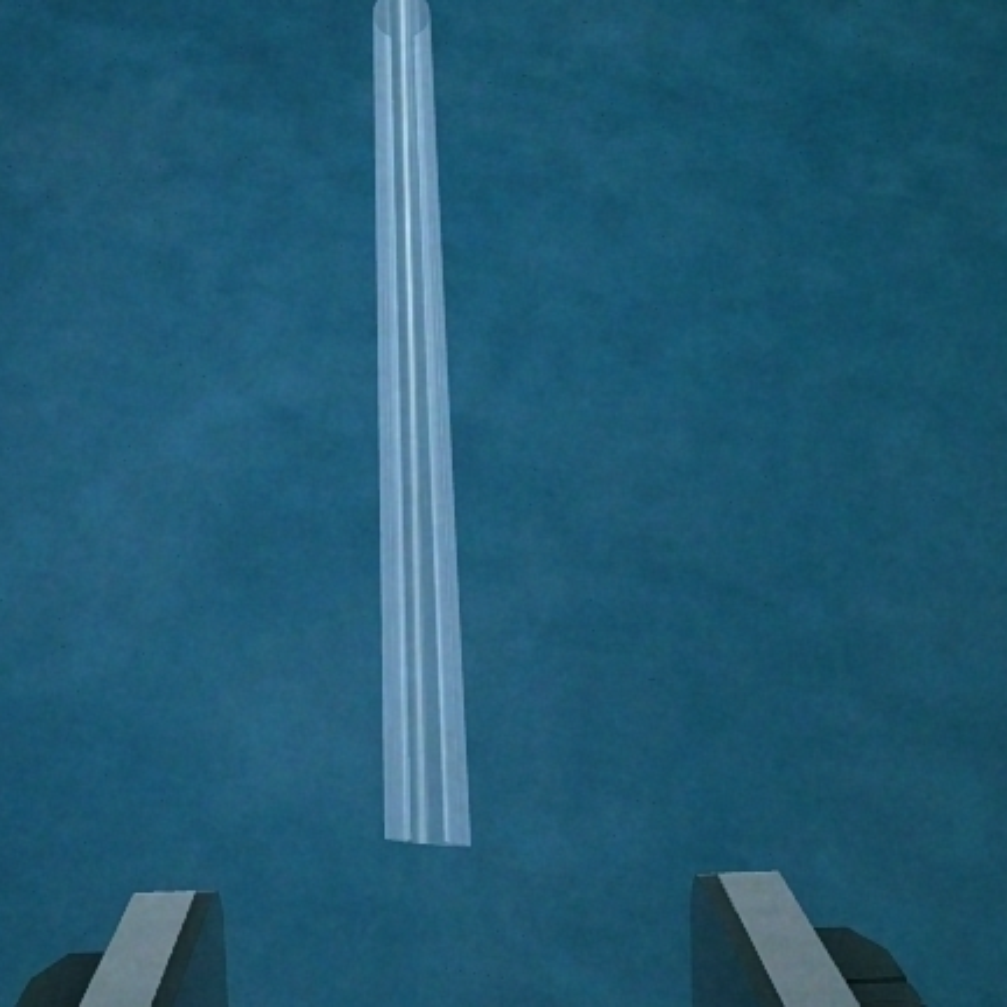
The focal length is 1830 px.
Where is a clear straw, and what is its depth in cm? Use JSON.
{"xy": [404, 455], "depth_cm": 26.8}
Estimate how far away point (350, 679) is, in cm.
25.5
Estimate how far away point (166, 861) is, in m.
0.237
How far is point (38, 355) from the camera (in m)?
0.298
